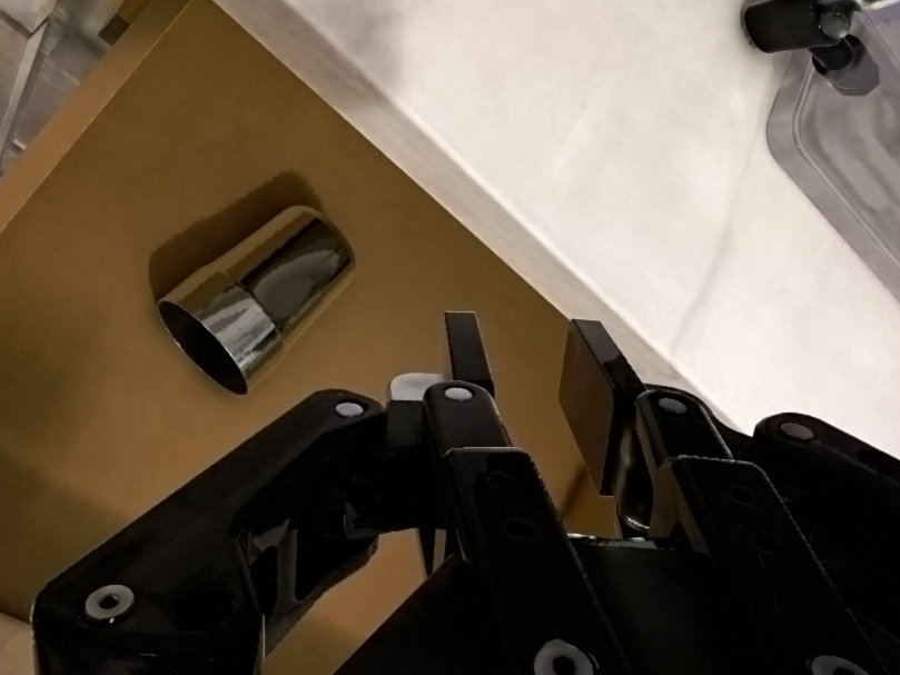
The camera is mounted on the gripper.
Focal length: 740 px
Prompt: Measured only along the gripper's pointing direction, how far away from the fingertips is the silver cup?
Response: 21.0 centimetres.

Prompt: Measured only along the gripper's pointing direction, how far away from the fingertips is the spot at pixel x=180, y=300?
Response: 19.6 centimetres.

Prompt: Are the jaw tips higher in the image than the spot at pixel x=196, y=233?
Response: No.

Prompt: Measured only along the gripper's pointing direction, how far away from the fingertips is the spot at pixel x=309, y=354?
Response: 27.0 centimetres.

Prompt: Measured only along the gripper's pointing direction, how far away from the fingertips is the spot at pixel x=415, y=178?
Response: 15.5 centimetres.

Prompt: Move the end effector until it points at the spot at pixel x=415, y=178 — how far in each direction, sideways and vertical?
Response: Move 1.9 centimetres to the left and 0.8 centimetres up.

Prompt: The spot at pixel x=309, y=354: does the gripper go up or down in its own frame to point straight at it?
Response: In the gripper's own frame, the vertical direction toward the spot at pixel x=309, y=354 is down.

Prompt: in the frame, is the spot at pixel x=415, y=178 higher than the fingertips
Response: Yes.

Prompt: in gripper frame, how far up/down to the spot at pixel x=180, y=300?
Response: The TCP, moving up or down in the gripper frame to center on the spot at pixel x=180, y=300, needs to go 6.4 centimetres down.

